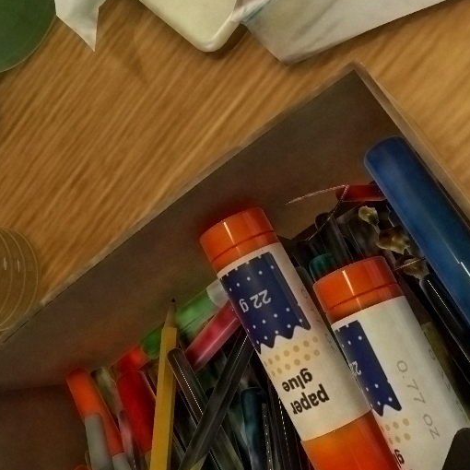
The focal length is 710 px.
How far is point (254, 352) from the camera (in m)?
0.278
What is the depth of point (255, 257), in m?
0.240
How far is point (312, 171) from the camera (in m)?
0.262
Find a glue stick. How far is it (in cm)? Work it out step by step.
Pixel: (371, 351)
Edge pixels: (365, 398), (439, 363)
Apparent size = √((439 - 365)² + (398 - 363)²) = 82 px
Real size ≈ 2.5 cm
Distance = focal length · real size / apparent size = 710 · 2.5 / 82 = 21.6 cm
